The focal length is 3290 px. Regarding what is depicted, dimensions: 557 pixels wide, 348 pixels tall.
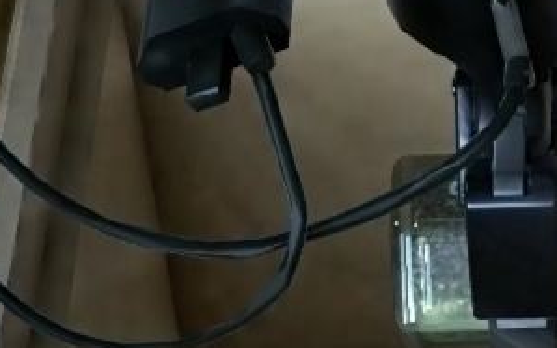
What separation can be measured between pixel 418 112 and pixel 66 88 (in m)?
0.15

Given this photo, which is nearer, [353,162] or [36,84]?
[36,84]

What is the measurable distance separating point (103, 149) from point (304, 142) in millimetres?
117

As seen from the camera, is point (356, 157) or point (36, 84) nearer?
point (36, 84)

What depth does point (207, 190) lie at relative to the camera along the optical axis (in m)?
1.29

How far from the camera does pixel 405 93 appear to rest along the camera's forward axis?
125.4 centimetres

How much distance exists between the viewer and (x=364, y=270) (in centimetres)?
132.0

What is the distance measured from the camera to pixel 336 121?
49.82 inches

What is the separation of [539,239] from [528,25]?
0.06 meters

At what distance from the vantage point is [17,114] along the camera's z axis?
3.715 feet

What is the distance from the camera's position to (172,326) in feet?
4.38

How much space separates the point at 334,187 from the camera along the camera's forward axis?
4.229 ft

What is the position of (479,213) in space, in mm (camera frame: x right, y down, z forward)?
(58, 11, 952)

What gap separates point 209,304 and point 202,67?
0.44 metres

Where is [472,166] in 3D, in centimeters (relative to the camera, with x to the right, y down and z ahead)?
(5.7, -0.2, 96.0)

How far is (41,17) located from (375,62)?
14.2cm

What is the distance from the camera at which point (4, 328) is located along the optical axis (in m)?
1.06

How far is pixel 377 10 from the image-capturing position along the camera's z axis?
1.23 meters

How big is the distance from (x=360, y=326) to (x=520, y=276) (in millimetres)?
372

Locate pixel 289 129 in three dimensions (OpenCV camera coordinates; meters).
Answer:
(0.004, -0.017, 1.270)
